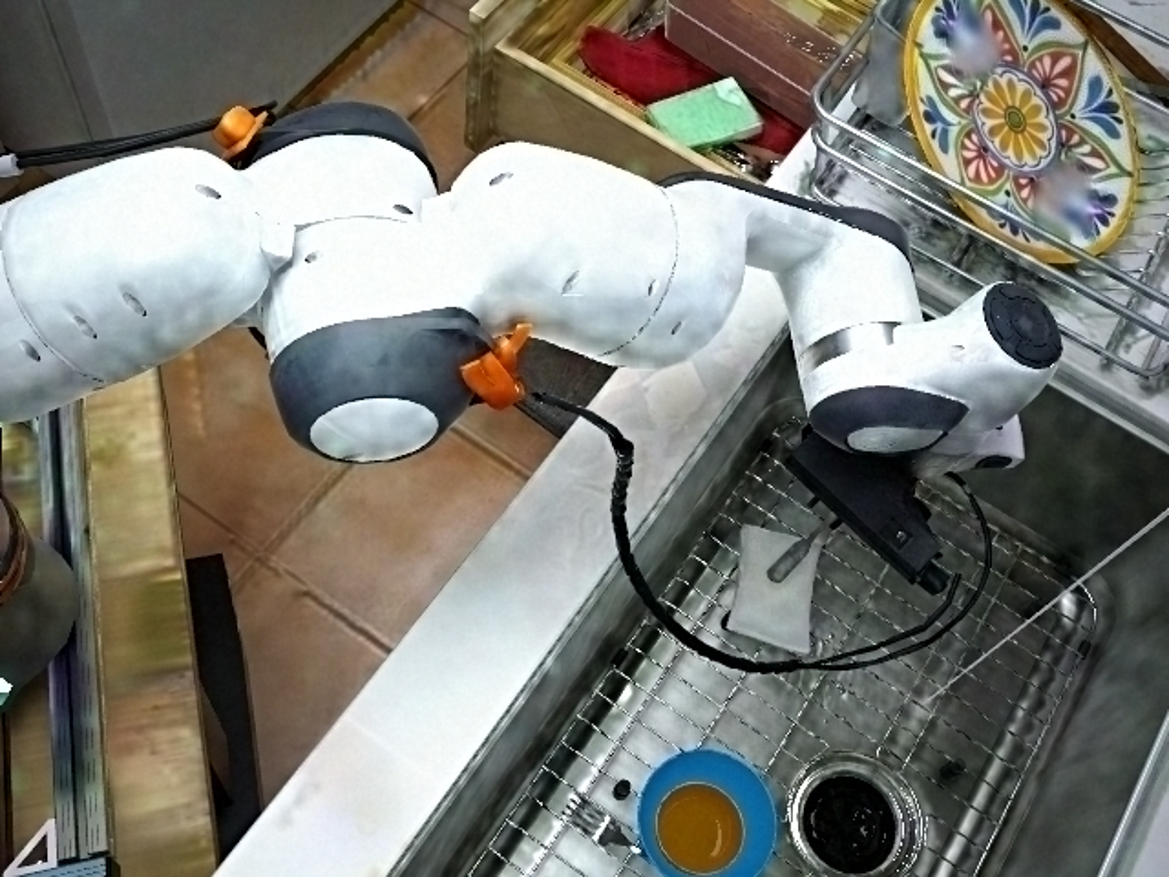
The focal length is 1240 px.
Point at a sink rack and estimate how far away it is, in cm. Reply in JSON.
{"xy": [623, 784], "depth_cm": 106.2}
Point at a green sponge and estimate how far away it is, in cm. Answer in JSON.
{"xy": [696, 126], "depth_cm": 129.0}
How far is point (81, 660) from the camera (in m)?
1.014
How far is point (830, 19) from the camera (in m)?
1.421
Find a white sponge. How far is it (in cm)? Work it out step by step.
Pixel: (755, 612)
Edges: (736, 584), (812, 595)
Size in the image = √((812 - 736)² + (595 - 584)²) = 77 px
Real size ≈ 7.2 cm
Distance from the camera = focal length · real size / size in the image = 1240 · 7.2 / 77 = 115.9 cm
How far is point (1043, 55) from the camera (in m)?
1.095
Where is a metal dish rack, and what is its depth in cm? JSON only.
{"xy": [817, 194], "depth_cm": 107.2}
